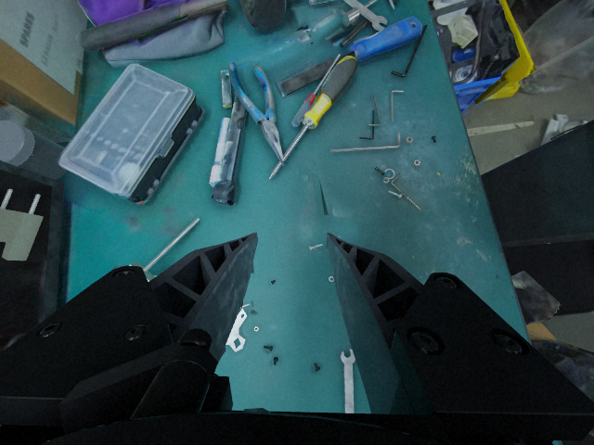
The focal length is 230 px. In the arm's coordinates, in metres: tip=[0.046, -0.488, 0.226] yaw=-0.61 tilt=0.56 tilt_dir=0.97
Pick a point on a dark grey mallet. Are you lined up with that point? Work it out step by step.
Dark grey mallet: at (122, 24)
Where the gripper would land: (294, 258)
Offset right in the image ≈ -0.241 m
Offset up in the image ≈ 0.313 m
Image right, in the arm's axes = (cos(yaw), sin(yaw)) = (cos(-0.61), sin(-0.61)) = (0.820, -0.573)
Image up, in the arm's axes = (-sin(yaw), cos(yaw)) = (0.573, 0.820)
Move = offset right * image right + offset up * image up = -0.241 * (0.820, -0.573) + 0.313 * (0.573, 0.820) = (-0.018, 0.395) m
Goal = tip + move = (0.046, -0.488) + (-0.018, 0.395) = (0.028, -0.093) m
Distance to move = sqrt((-0.018)^2 + 0.395^2) = 0.395 m
Lined up (within 0.02 m)? 0.395 >= 0.02, so no
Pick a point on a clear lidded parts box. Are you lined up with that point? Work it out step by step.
Clear lidded parts box: at (127, 151)
Where the gripper would land: (294, 258)
Offset right in the image ≈ -0.195 m
Offset up in the image ≈ 0.118 m
Image right, in the arm's axes = (cos(yaw), sin(yaw)) = (cos(-0.61), sin(-0.61)) = (0.820, -0.573)
Image up, in the arm's axes = (-sin(yaw), cos(yaw)) = (0.573, 0.820)
Move = offset right * image right + offset up * image up = -0.195 * (0.820, -0.573) + 0.118 * (0.573, 0.820) = (-0.092, 0.208) m
Goal = tip + move = (0.046, -0.488) + (-0.092, 0.208) = (-0.046, -0.280) m
Distance to move = sqrt((-0.092)^2 + 0.208^2) = 0.227 m
Lined up (within 0.02 m)? 0.227 >= 0.02, so no
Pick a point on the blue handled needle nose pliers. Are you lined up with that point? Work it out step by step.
Blue handled needle nose pliers: at (268, 131)
Where the gripper would land: (294, 258)
Offset right in the image ≈ -0.037 m
Offset up in the image ≈ 0.167 m
Image right, in the arm's axes = (cos(yaw), sin(yaw)) = (cos(-0.61), sin(-0.61)) = (0.820, -0.573)
Image up, in the arm's axes = (-sin(yaw), cos(yaw)) = (0.573, 0.820)
Move = offset right * image right + offset up * image up = -0.037 * (0.820, -0.573) + 0.167 * (0.573, 0.820) = (0.065, 0.158) m
Goal = tip + move = (0.046, -0.488) + (0.065, 0.158) = (0.111, -0.330) m
Distance to move = sqrt(0.065^2 + 0.158^2) = 0.171 m
Lined up (within 0.02 m)? 0.171 >= 0.02, so no
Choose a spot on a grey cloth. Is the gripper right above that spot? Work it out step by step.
Grey cloth: at (201, 33)
Where the gripper would land: (294, 258)
Offset right in the image ≈ -0.142 m
Offset up in the image ≈ 0.325 m
Image right, in the arm's axes = (cos(yaw), sin(yaw)) = (cos(-0.61), sin(-0.61)) = (0.820, -0.573)
Image up, in the arm's axes = (-sin(yaw), cos(yaw)) = (0.573, 0.820)
Move = offset right * image right + offset up * image up = -0.142 * (0.820, -0.573) + 0.325 * (0.573, 0.820) = (0.070, 0.348) m
Goal = tip + move = (0.046, -0.488) + (0.070, 0.348) = (0.116, -0.140) m
Distance to move = sqrt(0.070^2 + 0.348^2) = 0.355 m
Lined up (within 0.02 m)? 0.355 >= 0.02, so no
